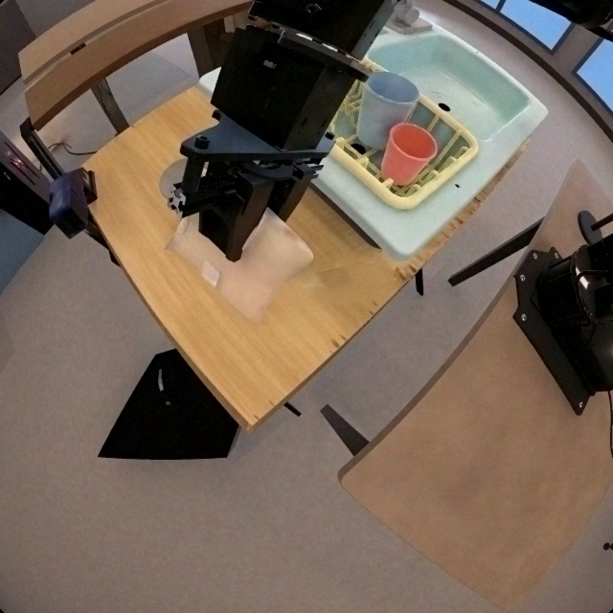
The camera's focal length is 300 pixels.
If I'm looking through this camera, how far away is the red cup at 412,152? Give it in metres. I'd say 0.240 metres.
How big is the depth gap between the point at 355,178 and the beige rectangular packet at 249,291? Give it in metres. Looks like 0.033 metres.
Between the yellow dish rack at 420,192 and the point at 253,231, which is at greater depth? The yellow dish rack at 420,192 is the more distant one.
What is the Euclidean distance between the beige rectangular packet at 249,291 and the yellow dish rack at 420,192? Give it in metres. Estimated: 0.138 metres.
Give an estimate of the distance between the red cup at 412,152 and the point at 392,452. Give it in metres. It's about 0.294 metres.
